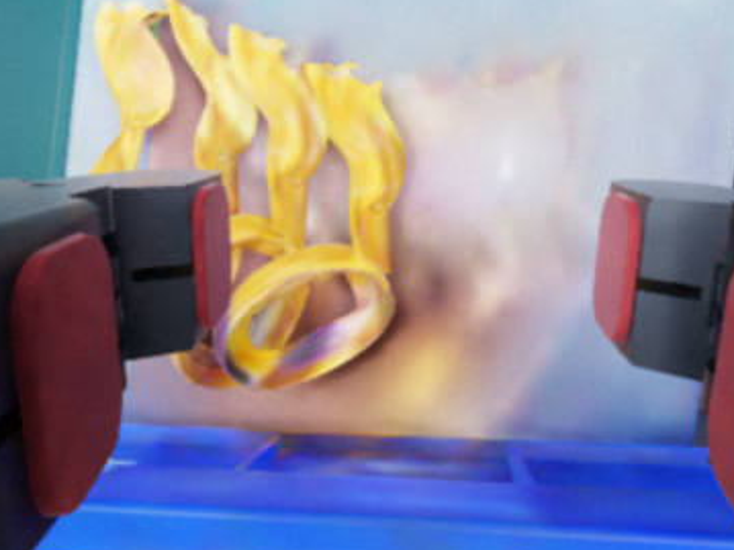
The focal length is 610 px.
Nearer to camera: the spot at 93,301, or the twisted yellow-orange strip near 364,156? the spot at 93,301
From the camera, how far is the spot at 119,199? 12.6 centimetres
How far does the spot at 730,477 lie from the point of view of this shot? 8.2 centimetres
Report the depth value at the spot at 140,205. 12.8 centimetres
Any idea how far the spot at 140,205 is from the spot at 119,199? 0.4 centimetres
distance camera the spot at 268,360 30.7 centimetres
